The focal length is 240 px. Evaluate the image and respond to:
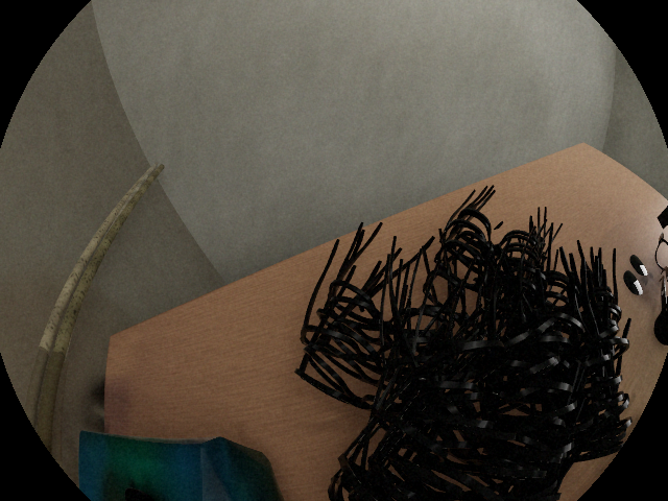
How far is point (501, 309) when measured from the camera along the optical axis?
191mm

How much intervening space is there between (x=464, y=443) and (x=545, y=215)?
386 mm

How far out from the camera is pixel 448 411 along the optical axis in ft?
0.386

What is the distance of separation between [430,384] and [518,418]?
76mm

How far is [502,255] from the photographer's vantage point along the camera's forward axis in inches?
7.37

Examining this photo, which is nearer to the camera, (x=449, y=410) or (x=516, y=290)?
(x=449, y=410)

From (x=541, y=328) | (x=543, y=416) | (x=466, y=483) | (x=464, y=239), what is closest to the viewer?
(x=466, y=483)

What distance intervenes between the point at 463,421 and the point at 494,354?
62 mm

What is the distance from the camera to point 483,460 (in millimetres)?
94

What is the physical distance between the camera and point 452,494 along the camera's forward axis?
86mm

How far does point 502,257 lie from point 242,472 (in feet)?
0.974

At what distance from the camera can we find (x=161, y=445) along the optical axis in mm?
114

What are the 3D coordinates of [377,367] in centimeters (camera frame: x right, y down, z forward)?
(4.0, 11.0, 20.4)

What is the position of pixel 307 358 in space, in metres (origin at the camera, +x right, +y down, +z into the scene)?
(-0.028, 0.114, 0.235)

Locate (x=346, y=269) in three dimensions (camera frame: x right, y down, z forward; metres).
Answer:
(0.016, 0.025, 0.311)

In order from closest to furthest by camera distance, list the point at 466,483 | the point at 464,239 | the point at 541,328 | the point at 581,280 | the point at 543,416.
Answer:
the point at 466,483, the point at 543,416, the point at 541,328, the point at 581,280, the point at 464,239

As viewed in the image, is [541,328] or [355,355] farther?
[355,355]

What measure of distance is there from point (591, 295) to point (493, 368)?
0.167 m

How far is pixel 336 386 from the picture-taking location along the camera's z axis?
0.221 metres

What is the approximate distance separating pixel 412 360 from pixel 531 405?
0.436ft

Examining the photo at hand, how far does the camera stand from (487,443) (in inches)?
4.45

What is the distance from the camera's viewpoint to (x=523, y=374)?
0.388 feet

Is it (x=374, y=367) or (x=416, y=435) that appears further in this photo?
(x=374, y=367)
